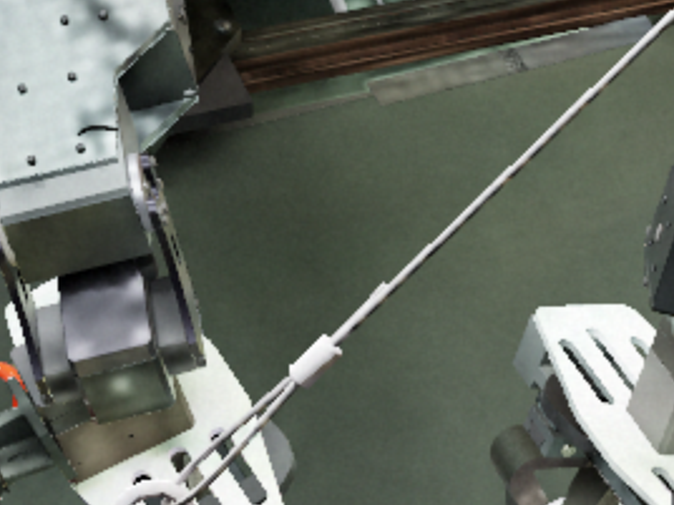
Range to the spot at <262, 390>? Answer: around 2.26 m
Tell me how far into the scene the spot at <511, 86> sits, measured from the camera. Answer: around 2.41 m
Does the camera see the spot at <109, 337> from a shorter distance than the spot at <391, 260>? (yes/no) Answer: yes
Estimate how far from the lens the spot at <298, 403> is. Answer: around 2.26 m
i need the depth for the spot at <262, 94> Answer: around 2.40 m
